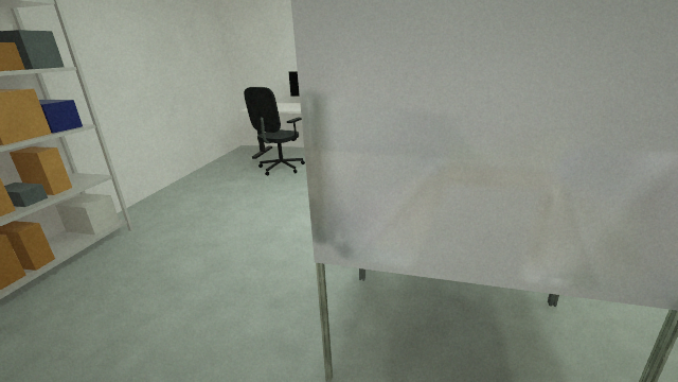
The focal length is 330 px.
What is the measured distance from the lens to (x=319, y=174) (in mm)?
1222

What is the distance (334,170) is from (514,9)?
0.71 meters

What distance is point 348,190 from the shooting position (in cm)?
121.5

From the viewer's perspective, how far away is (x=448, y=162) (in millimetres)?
1084

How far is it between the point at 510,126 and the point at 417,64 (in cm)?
33.5

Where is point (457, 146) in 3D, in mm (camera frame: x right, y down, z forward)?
(378, -141, 1059)

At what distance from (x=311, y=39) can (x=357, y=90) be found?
0.703ft

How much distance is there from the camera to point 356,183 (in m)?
1.20

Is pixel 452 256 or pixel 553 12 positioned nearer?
pixel 553 12

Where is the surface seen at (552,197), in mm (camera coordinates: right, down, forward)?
(671, 22, 1041)

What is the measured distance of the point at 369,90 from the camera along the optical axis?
106.5cm

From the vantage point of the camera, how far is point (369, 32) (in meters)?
1.00

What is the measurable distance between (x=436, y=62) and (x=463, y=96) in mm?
129

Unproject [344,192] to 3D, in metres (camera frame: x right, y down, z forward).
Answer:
(0.022, 0.006, 1.222)

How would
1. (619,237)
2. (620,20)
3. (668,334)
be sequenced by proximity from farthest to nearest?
(668,334), (619,237), (620,20)

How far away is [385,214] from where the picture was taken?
3.979 ft

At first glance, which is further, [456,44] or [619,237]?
[619,237]

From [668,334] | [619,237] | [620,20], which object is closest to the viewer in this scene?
[620,20]

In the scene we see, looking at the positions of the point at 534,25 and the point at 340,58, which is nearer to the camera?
the point at 534,25

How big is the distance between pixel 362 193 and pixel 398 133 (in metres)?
0.26

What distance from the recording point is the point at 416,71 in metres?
1.01

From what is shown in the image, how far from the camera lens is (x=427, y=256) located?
4.037 ft

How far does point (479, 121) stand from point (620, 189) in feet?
1.49
